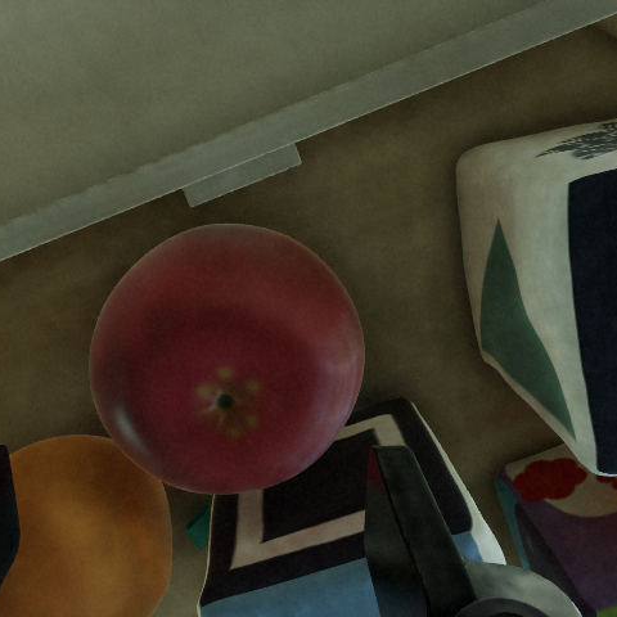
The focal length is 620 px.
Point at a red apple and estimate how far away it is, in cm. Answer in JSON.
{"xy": [226, 328], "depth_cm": 14.8}
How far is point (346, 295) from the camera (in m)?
0.170
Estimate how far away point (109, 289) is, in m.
0.220
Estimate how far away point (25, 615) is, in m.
0.171
